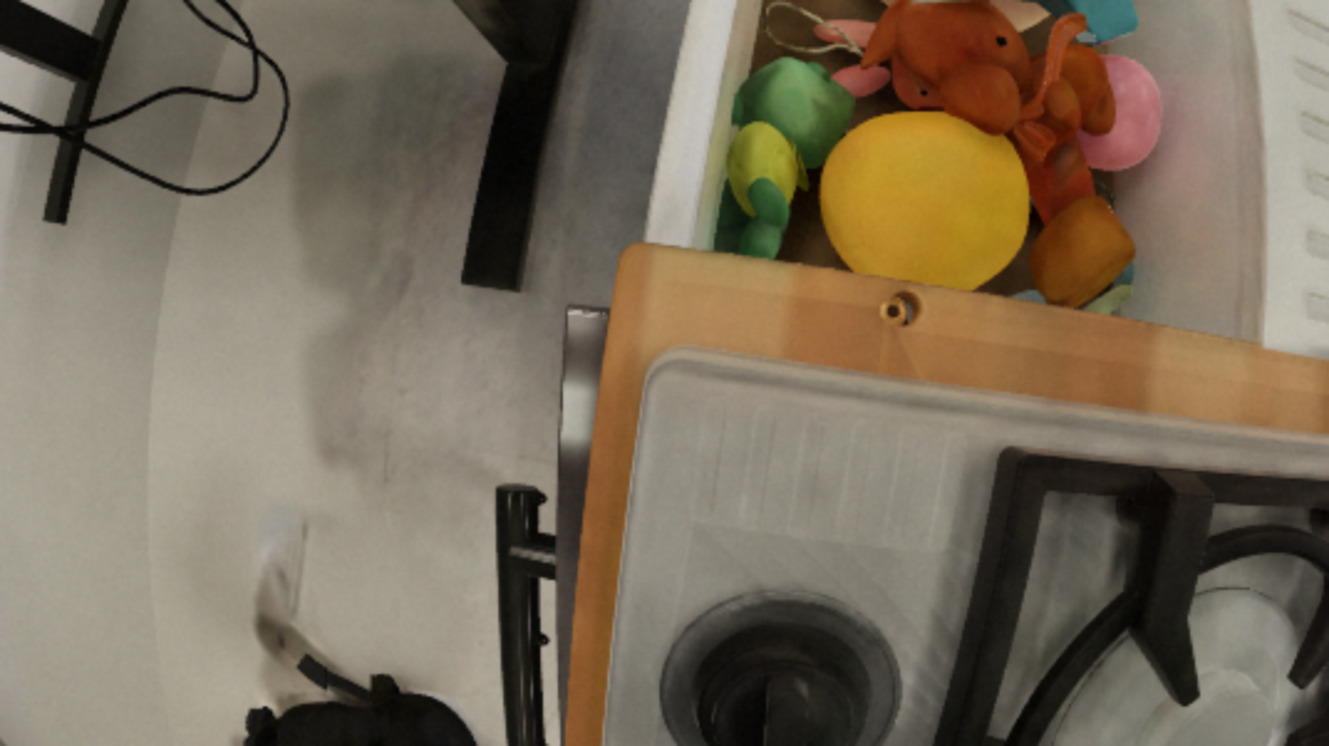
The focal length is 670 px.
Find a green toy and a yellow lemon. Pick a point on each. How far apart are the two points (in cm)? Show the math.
Green toy: pixel (759, 184), depth ≈ 18.3 cm
Yellow lemon: pixel (938, 189), depth ≈ 16.8 cm
Gap across the image ≈ 4.7 cm
Depth gap = 18.3 − 16.8 = 1.5 cm
Straight-line distance = √(gap across the image² + depth gap²) = √(4.7² + 1.5²) = 4.9 cm
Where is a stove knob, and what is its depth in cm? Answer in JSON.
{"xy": [802, 697], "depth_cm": 10.3}
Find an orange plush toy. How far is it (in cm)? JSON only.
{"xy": [983, 70], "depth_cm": 16.9}
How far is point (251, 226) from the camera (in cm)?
72.5
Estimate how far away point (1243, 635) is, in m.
0.120
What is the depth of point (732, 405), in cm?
12.6
